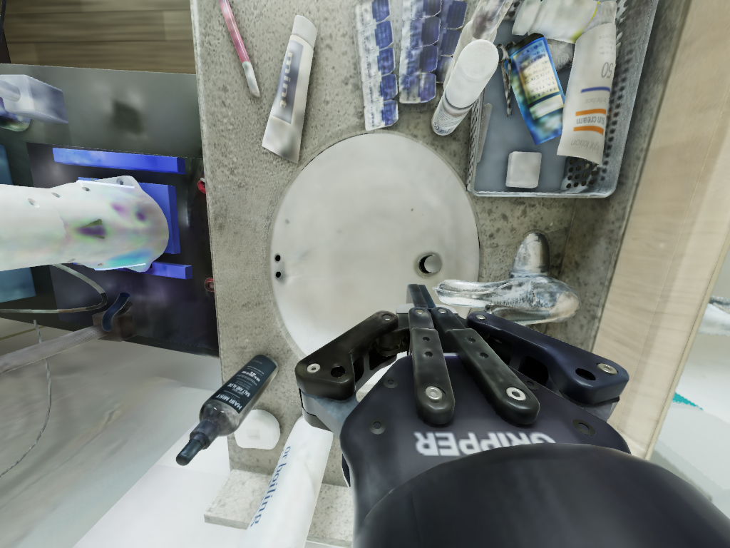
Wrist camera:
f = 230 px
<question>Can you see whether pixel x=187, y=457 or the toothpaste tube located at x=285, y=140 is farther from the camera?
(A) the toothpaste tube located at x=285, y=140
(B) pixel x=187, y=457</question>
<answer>(A)</answer>
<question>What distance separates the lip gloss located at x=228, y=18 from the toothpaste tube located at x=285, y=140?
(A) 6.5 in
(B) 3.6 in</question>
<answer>(A)</answer>
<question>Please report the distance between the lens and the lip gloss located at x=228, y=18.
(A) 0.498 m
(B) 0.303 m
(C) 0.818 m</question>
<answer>(B)</answer>
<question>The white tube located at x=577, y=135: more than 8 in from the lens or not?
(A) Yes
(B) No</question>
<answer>(A)</answer>
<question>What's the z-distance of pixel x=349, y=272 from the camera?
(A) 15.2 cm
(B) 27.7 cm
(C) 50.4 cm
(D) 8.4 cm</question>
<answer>(C)</answer>
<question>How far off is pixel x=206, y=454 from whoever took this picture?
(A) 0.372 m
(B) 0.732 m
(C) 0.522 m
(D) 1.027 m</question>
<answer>(C)</answer>
